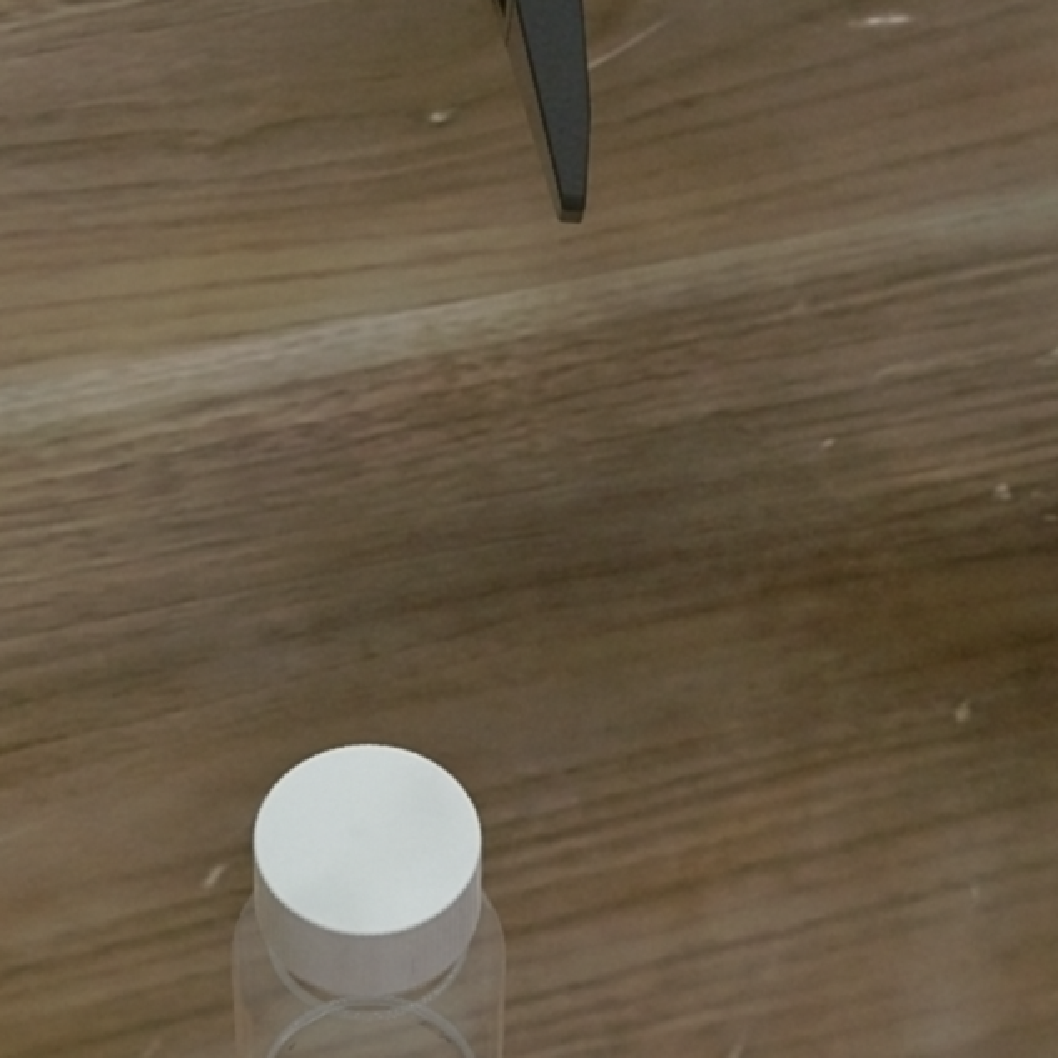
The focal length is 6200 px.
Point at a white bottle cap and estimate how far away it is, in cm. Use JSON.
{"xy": [361, 886], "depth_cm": 100.0}
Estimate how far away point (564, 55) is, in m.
0.98
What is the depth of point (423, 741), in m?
1.11
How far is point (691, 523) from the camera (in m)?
1.14
